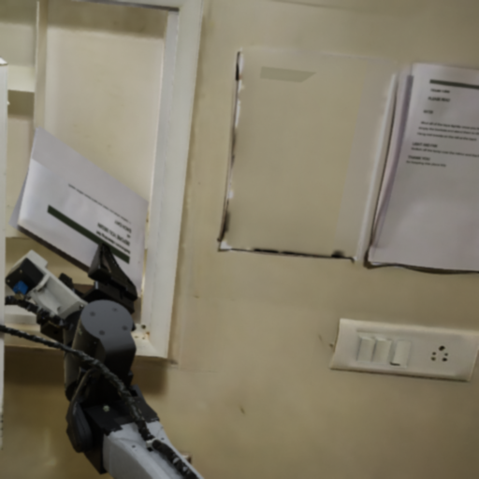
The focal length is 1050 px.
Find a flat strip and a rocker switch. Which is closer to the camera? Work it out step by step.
Flat strip: pixel (274, 73), depth: about 136.8 cm
Rocker switch: pixel (367, 343), depth: about 155.4 cm
Comparison: 136.8 < 155.4
Closer: flat strip
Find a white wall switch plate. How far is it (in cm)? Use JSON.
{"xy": [440, 346], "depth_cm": 156.5}
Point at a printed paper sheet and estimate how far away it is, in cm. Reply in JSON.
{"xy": [79, 215], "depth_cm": 130.4}
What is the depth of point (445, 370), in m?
1.59
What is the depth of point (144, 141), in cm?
141.0
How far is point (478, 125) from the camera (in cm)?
140.8
